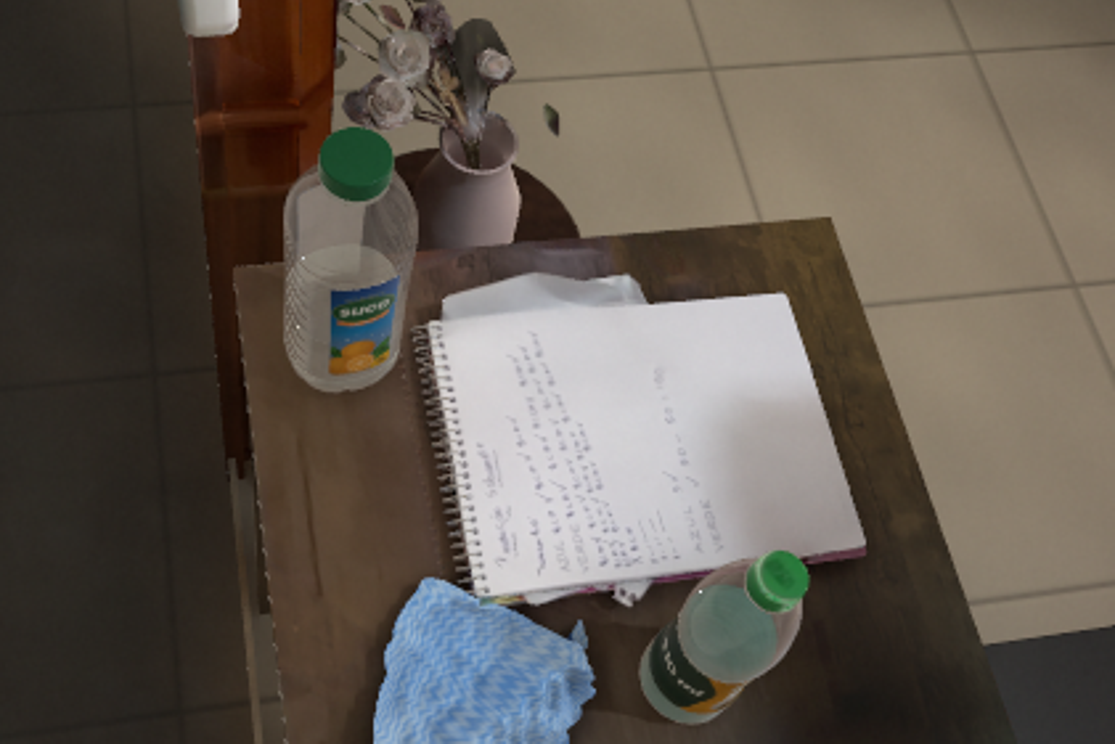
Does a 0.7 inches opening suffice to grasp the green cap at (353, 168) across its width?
No

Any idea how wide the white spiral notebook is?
11.1 inches

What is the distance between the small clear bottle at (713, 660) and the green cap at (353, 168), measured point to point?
13.6 inches

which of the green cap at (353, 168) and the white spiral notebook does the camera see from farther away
The white spiral notebook

